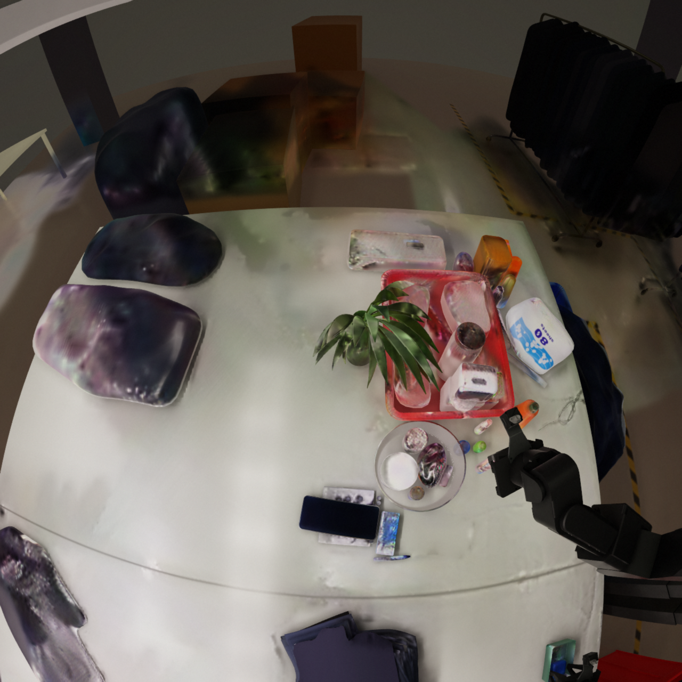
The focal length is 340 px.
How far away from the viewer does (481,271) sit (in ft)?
2.870

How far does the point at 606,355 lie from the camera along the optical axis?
1.009 m

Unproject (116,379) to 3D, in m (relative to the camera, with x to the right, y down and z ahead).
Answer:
(-0.574, 0.097, 0.735)

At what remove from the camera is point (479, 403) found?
679mm

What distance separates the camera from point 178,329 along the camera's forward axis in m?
0.818

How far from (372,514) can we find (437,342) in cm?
45.9

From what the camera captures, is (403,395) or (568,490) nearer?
(568,490)

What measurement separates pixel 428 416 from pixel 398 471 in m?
0.131

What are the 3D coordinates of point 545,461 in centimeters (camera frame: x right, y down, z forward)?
(30.7, 18.1, 42.5)

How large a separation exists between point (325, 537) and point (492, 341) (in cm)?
60.8

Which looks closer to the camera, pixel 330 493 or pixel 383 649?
pixel 383 649

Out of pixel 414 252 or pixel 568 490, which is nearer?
pixel 568 490

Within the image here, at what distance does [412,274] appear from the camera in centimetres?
87.6

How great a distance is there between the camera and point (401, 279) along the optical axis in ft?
2.928

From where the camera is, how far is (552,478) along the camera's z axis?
368 millimetres

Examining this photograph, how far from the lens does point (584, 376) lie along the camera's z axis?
0.938 metres

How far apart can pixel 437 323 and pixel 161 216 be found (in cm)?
102.5
